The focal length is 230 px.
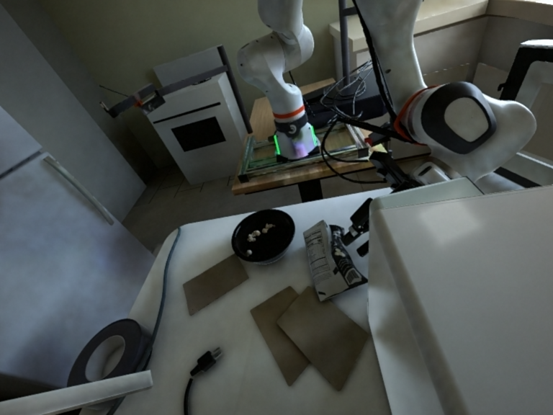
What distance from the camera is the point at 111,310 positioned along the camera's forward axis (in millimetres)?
1159

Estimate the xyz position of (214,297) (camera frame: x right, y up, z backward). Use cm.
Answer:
(-15.5, -22.5, -56.3)

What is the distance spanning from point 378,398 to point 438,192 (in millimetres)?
340

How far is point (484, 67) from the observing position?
1.332 meters

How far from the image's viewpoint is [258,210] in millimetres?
1958

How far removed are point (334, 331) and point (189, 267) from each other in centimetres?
43.7

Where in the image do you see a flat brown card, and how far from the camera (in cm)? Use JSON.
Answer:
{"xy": [343, 346], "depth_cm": 41.6}

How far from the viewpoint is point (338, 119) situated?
0.482 metres

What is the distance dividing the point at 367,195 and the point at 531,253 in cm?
53.1

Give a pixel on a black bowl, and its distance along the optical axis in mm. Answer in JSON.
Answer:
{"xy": [270, 241], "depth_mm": 650}

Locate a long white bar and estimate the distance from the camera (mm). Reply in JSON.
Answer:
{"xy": [29, 405], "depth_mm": 259}

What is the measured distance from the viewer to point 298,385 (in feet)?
1.298

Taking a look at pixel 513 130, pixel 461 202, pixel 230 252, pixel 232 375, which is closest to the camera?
pixel 461 202

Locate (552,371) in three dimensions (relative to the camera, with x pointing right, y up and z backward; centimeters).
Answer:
(15.1, -8.9, -12.3)

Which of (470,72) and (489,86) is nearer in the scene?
(489,86)

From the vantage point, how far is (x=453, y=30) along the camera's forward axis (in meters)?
1.311

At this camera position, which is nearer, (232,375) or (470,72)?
(232,375)

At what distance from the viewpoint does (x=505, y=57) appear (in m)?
1.203

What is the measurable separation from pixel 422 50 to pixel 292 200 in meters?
1.294

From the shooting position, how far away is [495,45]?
4.096 ft
